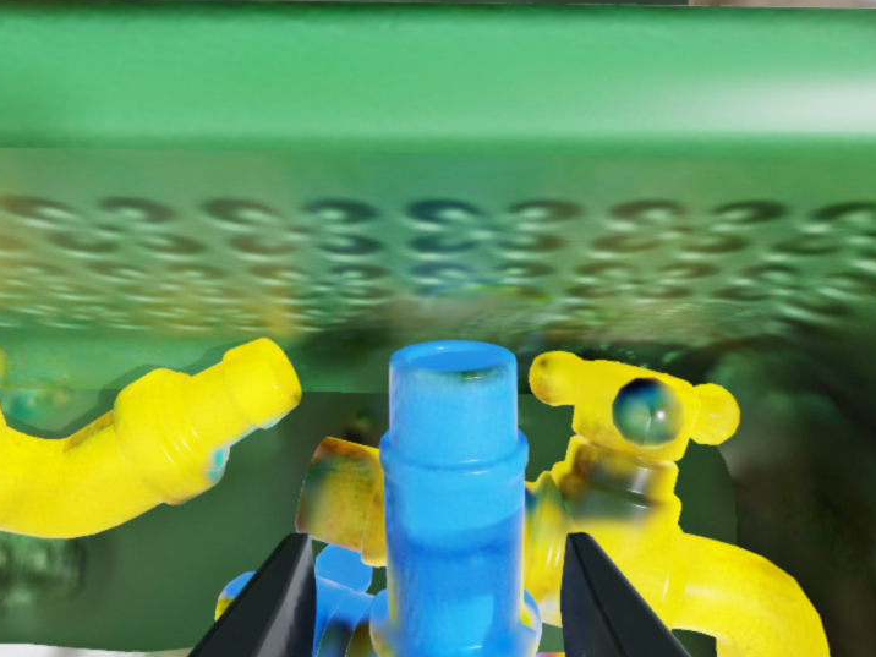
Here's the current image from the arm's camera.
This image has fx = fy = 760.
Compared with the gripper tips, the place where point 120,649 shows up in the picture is lower.
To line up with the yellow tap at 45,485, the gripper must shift left.
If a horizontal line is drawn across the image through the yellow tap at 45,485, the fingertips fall below it.
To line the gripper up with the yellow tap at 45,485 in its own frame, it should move 7.0 cm to the left and 1.0 cm down.
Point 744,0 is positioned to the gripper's right.
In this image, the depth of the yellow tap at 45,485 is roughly 13.5 cm.
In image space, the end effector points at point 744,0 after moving up.
